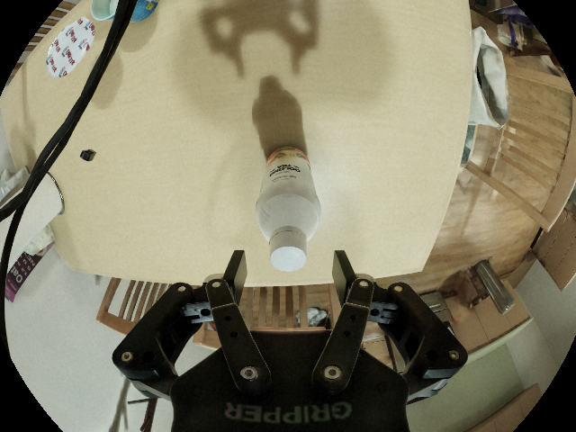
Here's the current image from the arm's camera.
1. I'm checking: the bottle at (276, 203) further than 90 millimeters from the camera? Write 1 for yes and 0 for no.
1
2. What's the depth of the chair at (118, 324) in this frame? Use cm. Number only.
59.6
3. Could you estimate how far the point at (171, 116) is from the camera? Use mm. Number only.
286
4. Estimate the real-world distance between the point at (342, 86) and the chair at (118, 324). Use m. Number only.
1.041
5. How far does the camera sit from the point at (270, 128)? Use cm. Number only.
30.5
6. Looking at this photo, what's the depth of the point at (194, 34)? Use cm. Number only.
21.4
